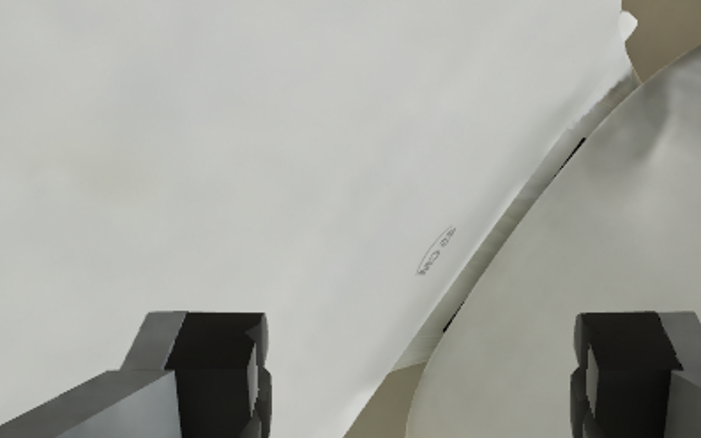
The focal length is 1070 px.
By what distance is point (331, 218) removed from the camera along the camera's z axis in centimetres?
38.9

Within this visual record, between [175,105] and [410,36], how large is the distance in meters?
0.089

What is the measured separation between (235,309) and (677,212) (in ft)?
0.835

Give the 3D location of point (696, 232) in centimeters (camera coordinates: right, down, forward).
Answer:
(17.2, 0.7, 52.7)

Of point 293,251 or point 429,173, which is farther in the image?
point 429,173

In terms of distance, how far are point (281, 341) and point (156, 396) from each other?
30.3 cm

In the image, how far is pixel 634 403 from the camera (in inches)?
4.72

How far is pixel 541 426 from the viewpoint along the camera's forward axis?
0.564 metres

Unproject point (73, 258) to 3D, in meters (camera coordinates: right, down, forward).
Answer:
(-0.081, 0.012, 0.318)

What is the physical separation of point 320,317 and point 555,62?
13.8 cm

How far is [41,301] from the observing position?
12.65 inches

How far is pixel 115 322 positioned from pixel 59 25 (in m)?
0.116

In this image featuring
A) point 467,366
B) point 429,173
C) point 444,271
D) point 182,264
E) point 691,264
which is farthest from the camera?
point 467,366

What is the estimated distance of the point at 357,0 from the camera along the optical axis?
328mm

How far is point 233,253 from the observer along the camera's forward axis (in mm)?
366

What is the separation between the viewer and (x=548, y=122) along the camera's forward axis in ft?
1.514

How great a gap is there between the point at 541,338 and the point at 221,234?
260mm

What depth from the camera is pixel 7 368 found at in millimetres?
332

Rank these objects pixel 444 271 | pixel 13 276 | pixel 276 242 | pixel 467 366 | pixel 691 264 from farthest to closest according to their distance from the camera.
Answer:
1. pixel 467 366
2. pixel 691 264
3. pixel 444 271
4. pixel 276 242
5. pixel 13 276

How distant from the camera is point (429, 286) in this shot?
48.5 cm

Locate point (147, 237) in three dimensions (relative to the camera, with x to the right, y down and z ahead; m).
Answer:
(-0.062, 0.006, 0.333)

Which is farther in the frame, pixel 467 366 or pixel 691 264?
pixel 467 366

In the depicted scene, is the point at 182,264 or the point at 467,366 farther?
the point at 467,366
